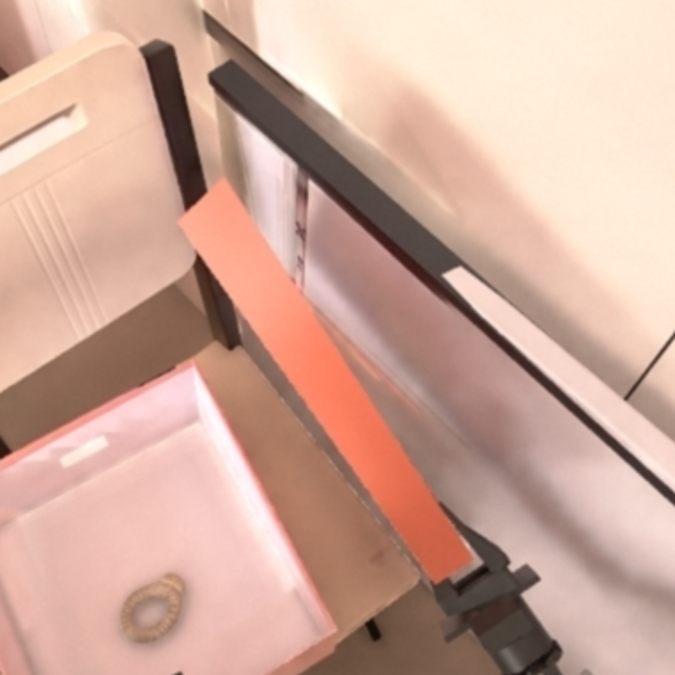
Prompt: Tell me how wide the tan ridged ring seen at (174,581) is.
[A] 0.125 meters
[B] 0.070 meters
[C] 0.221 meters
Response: B

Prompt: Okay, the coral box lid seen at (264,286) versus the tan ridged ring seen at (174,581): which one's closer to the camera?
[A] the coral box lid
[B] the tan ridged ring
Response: A

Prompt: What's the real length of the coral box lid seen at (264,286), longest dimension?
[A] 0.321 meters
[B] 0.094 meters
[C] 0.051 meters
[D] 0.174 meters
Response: A

